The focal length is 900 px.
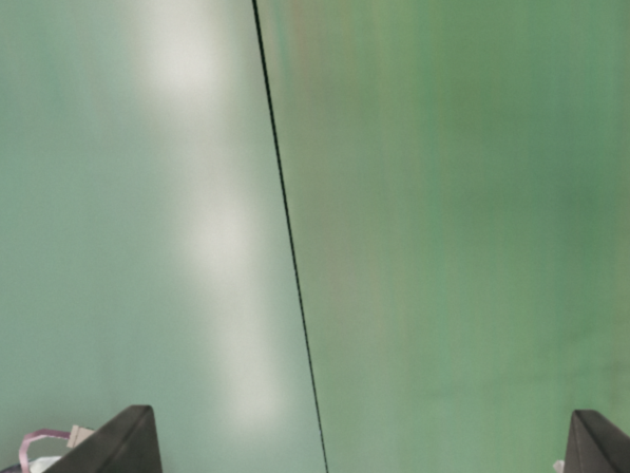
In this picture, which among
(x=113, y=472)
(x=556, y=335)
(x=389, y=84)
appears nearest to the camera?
(x=113, y=472)

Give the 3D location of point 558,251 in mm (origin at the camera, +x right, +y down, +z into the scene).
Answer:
(46, 3, 169)

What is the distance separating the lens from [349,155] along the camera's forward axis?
0.530 ft

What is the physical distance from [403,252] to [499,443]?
0.170ft

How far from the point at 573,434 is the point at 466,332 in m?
0.069

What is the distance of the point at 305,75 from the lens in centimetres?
15.5

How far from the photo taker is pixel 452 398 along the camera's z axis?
187 millimetres

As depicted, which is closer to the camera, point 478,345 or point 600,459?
point 600,459

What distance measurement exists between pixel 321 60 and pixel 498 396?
8.0 cm

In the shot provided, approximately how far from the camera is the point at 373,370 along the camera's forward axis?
18.5 centimetres

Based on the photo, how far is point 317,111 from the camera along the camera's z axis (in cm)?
15.8

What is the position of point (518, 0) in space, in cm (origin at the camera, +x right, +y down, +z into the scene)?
(3.3, -3.8, 14.6)

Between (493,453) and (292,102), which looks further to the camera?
(493,453)

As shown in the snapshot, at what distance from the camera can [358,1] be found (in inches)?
5.82

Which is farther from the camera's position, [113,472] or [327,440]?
[327,440]

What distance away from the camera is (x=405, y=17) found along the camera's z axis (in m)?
0.149

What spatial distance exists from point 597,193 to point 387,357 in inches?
2.08

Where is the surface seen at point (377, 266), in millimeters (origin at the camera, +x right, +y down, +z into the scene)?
(12, 6, 172)

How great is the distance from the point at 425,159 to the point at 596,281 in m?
0.042

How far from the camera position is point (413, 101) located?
0.156 metres

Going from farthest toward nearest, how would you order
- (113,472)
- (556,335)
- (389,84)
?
(556,335) → (389,84) → (113,472)

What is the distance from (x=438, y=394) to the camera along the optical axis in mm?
187

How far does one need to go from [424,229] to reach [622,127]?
1.55 inches
